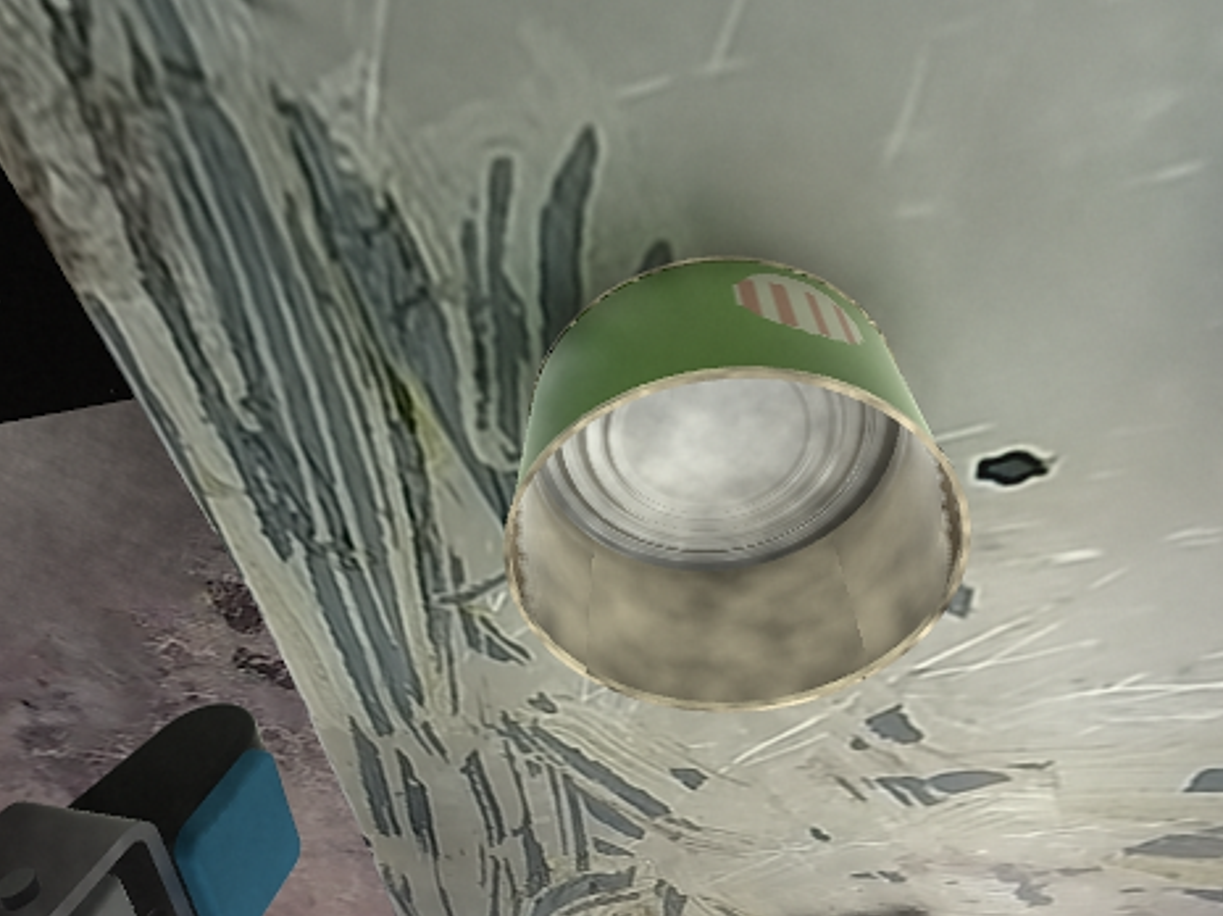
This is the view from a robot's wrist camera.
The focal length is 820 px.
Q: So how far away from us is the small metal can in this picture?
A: Approx. 219 mm.
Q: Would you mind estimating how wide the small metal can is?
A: Approx. 99 mm.
